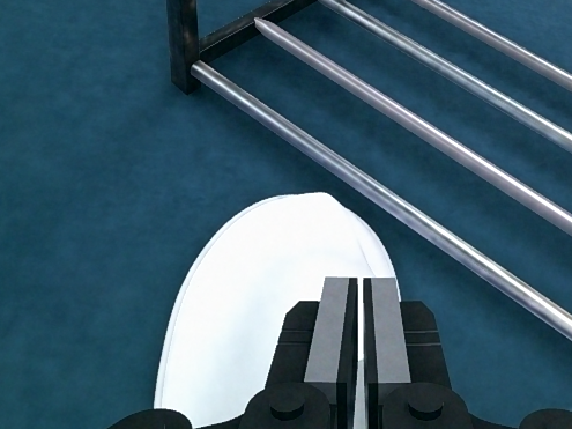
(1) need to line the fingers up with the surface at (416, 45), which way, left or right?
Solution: right
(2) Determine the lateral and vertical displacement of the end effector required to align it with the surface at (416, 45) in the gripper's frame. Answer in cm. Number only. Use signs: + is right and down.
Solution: [3.3, -1.9]
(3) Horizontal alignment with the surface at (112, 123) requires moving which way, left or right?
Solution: left
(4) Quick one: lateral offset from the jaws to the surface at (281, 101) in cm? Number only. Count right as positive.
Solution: -5.4
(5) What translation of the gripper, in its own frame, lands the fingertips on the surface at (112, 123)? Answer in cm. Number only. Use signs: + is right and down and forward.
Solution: [-14.7, 1.7, 24.3]
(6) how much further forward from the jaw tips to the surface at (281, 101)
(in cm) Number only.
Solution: 28.0
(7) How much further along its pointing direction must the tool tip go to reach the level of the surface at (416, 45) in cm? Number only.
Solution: 31.0
